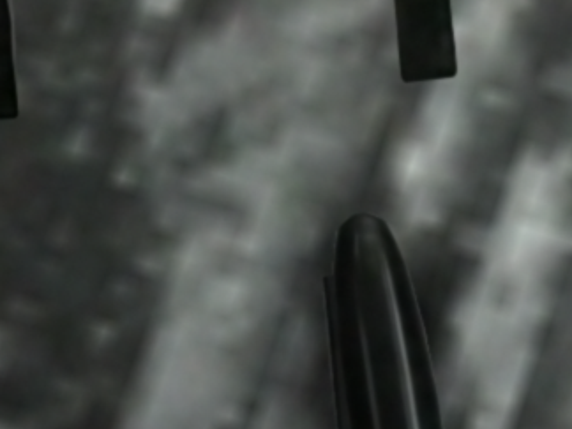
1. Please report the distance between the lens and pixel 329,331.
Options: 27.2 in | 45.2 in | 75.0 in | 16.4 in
27.2 in
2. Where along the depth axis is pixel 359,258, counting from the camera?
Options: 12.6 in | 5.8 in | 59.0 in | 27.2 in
27.2 in
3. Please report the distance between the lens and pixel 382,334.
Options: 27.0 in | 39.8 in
27.0 in
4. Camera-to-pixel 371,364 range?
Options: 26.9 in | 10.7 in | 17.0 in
26.9 in
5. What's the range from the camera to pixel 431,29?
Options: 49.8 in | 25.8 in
25.8 in
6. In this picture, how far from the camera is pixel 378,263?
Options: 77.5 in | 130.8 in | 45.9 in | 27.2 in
27.2 in
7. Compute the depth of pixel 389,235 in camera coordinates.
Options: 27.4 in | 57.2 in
27.4 in
